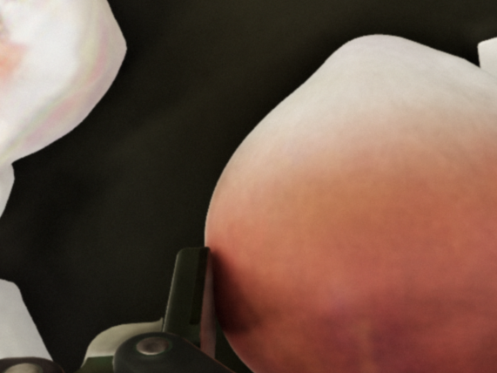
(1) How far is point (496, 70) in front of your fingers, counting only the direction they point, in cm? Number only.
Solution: 1.8
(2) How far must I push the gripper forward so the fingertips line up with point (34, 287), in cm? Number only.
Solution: 3.7
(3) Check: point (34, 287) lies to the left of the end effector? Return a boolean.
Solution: True
